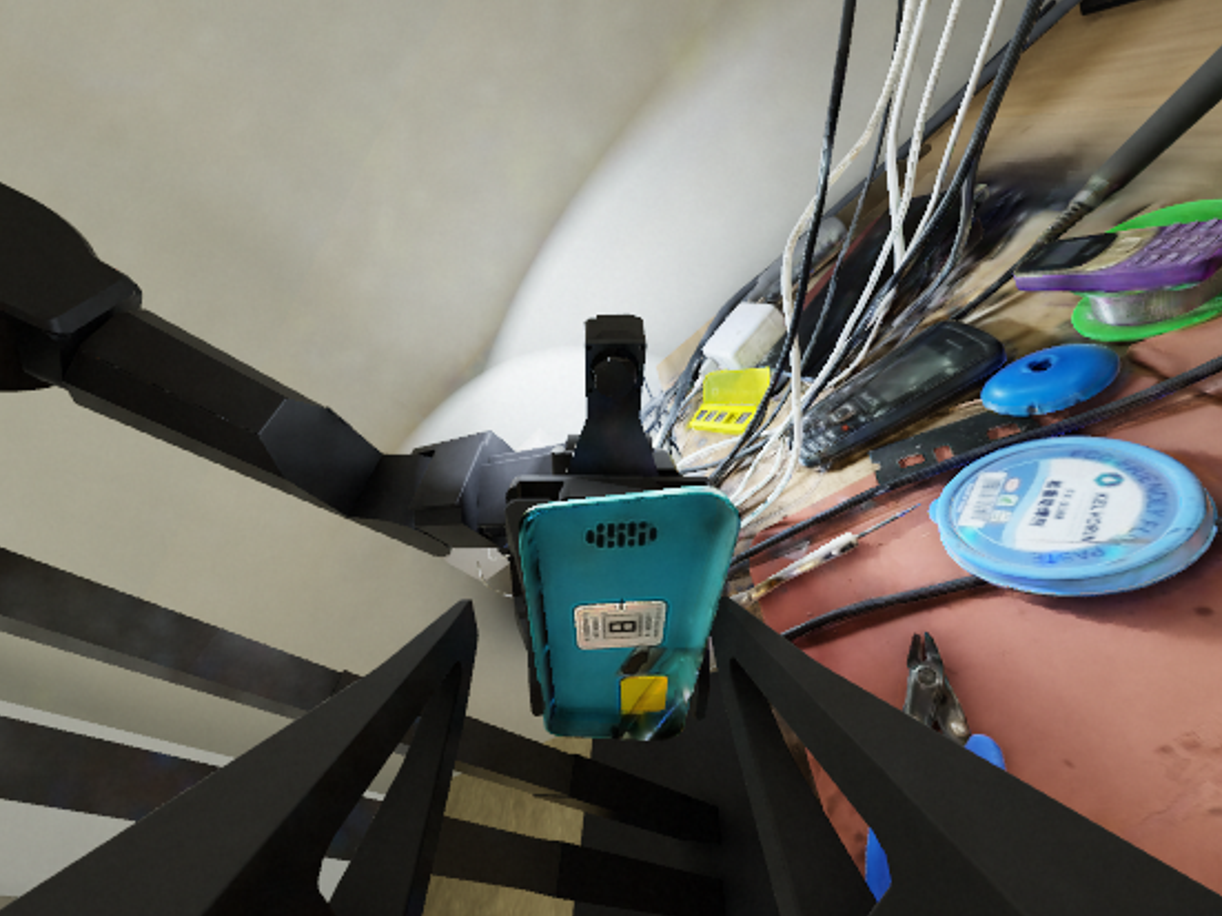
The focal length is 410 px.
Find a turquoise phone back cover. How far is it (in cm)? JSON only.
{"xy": [613, 644], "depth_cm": 12.6}
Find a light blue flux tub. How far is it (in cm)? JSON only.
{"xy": [1145, 531], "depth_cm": 14.4}
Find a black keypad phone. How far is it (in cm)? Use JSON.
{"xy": [943, 367], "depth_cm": 24.0}
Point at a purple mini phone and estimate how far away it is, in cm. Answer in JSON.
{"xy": [1183, 253], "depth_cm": 16.1}
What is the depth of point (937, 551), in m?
0.20
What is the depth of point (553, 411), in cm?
63.0
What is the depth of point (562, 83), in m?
0.40
